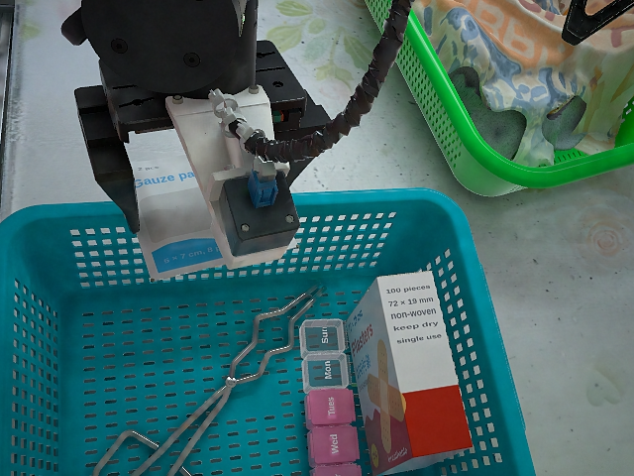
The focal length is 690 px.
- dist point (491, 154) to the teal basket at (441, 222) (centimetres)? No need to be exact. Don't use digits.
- eight centimetres
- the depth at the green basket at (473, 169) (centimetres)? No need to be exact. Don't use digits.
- sixty-four centimetres
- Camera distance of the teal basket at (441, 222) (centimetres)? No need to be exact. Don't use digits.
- fifty-five centimetres
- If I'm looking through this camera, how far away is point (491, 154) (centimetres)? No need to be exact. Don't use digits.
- fifty-eight centimetres
